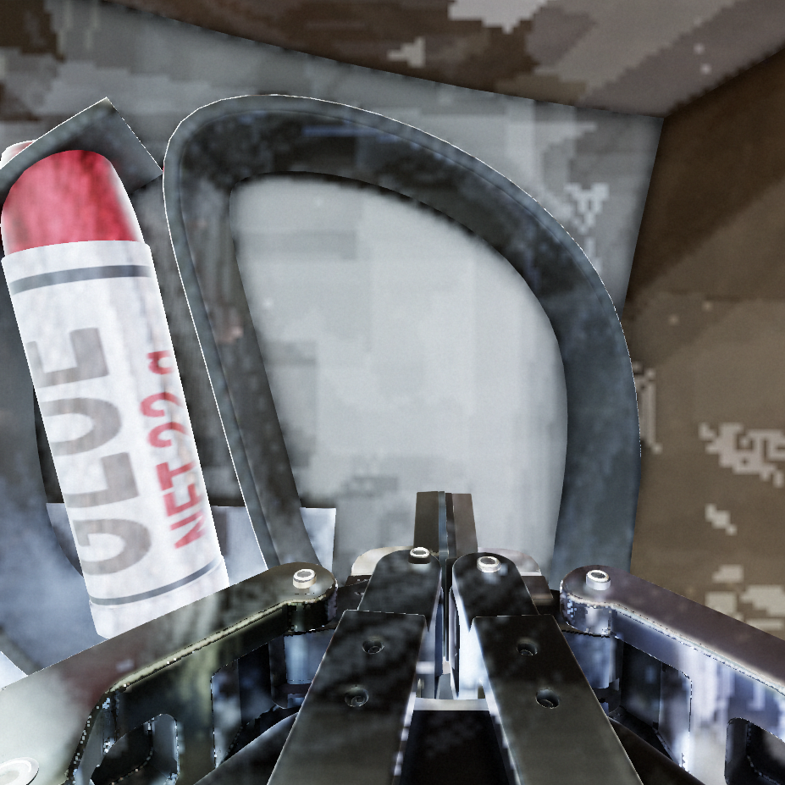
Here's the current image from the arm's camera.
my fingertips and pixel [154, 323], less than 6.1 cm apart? nope
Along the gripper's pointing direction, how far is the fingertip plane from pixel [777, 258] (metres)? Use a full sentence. Ignoring sideways offset, pixel [777, 258] is ahead of the fingertips along the approach axis by 0.010 m.
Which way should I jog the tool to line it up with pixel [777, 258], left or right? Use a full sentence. From the hand's current position, pixel [777, 258] is to the right.
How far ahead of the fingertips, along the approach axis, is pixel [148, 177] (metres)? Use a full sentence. The gripper's remaining advance to be level with pixel [148, 177] is 0.039 m.
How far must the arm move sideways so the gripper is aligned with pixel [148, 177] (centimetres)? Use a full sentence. Centering the tool tip on pixel [148, 177] calls for a sideways translation of 8.7 cm left.
